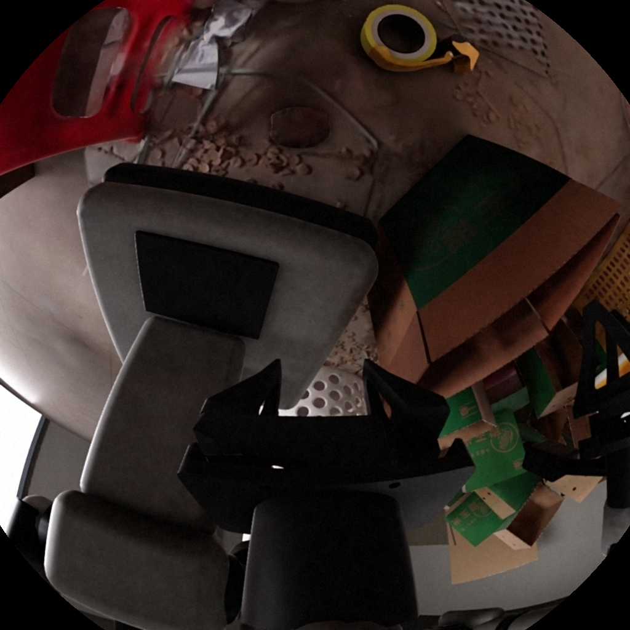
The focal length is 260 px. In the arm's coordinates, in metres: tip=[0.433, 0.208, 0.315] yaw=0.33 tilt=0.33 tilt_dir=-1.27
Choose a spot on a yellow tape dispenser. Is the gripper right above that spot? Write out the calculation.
Yellow tape dispenser: at (424, 58)
Going straight down, the gripper lands at: (319, 188)
Offset right in the picture: about 0.150 m
Offset up in the picture: about 0.251 m
Picture right, in the arm's axes = (cos(yaw), sin(yaw)) = (cos(0.33), sin(0.33)) = (0.946, 0.324)
Picture up, in the arm's axes = (-sin(yaw), cos(yaw)) = (-0.324, 0.946)
Move = offset right * picture right + offset up * picture up = 0.150 * (0.946, 0.324) + 0.251 * (-0.324, 0.946) = (0.061, 0.286) m
Goal = tip + move = (0.433, 0.208) + (0.061, 0.286) = (0.494, 0.494) m
Distance to move = sqrt(0.061^2 + 0.286^2) = 0.292 m
Lined up (within 0.02 m)? 0.292 >= 0.02, so no
